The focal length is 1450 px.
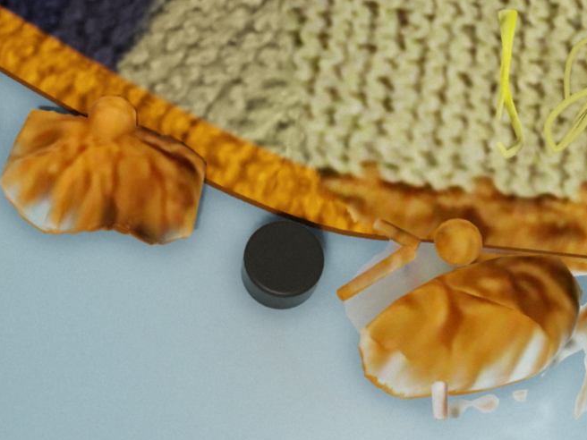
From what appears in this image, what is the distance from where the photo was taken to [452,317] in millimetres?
284

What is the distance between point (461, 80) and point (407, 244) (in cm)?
4.0

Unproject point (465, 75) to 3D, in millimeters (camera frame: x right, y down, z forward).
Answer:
(36, -31, 307)

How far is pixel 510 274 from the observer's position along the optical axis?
0.289 meters

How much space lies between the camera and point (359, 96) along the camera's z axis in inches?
11.92

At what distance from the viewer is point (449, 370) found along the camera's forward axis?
283 millimetres

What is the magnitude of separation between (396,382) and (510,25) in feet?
0.269

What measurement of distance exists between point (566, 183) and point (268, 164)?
0.204 ft

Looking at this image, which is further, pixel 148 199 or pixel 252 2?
pixel 252 2

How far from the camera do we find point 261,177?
29.5 cm

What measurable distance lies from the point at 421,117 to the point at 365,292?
0.039 metres

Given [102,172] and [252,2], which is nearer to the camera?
[102,172]

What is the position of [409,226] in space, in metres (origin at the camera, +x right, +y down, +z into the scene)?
(0.024, 0.001, 0.296)

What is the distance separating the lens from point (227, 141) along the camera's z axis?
29.6cm

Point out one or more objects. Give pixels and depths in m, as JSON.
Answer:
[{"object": "yellow strings", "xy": [573, 134], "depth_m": 0.303}]

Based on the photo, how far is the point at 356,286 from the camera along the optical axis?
287 mm

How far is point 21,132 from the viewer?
29.3 centimetres
